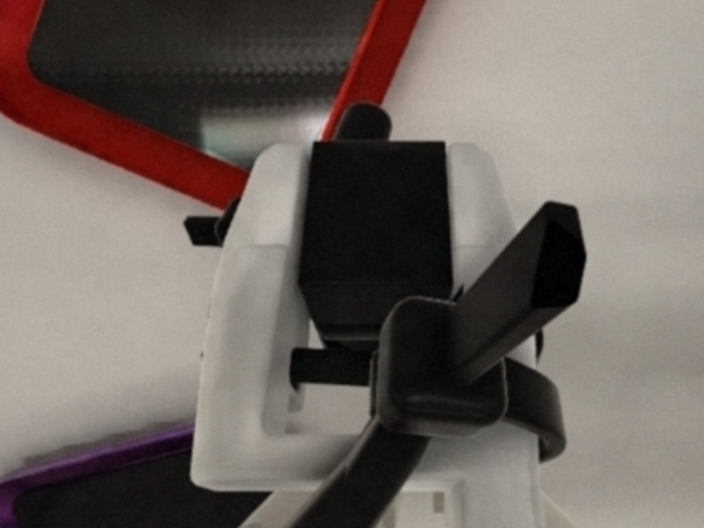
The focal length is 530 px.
Which has the larger distance to the camera, the spot at column 340, row 68 or the spot at column 57, row 313? spot at column 57, row 313
camera to the spot at column 64, row 275 distance pls
Report lengths in metres. Just the number. 0.140
Say how far the spot at column 51, row 89 is from the spot at column 340, row 68. Report lengths in metres. Just the number. 0.067
Tell me the distance from the camera to the spot at column 669, row 89. Report lengths in metres. Just the number. 0.120
From the camera, how far is the spot at column 606, row 236? Report lengths in metres. Just the number. 0.130
How far is the spot at column 424, row 374 from where the picture was taken? Report lengths in metres. Just the number. 0.024
If I'm looking through this camera, how far away is the spot at column 51, row 89? Report lengths in metres. Just the number. 0.127
Tell me how far it is between the spot at column 424, row 374 and the spot at column 669, row 89. Report lengths in metres. Just the number. 0.131
